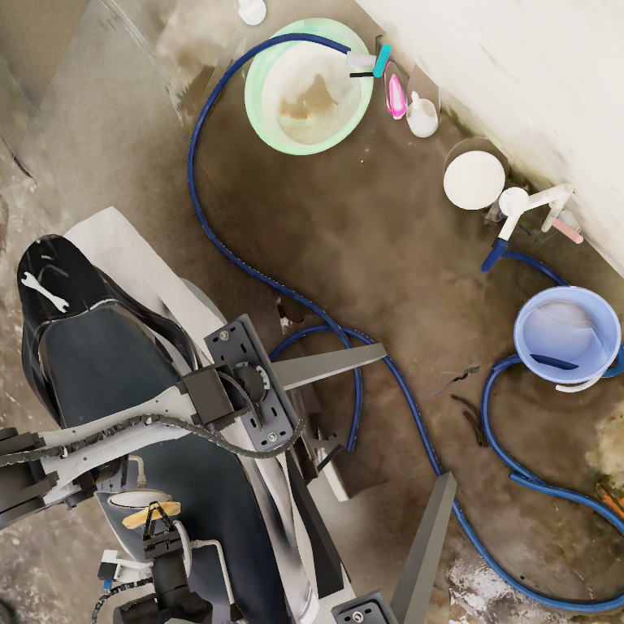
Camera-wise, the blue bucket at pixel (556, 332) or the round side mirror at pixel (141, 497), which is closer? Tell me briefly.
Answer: The round side mirror, by the look of it.
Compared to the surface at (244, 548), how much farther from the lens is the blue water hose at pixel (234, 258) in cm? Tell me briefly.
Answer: The blue water hose at pixel (234, 258) sits 83 cm further back.
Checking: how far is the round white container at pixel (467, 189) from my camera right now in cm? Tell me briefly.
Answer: 167 cm.
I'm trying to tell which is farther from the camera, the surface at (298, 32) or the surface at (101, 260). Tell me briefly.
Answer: The surface at (298, 32) is the more distant one.
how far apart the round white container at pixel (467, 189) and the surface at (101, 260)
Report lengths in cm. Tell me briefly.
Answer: It's about 109 cm.
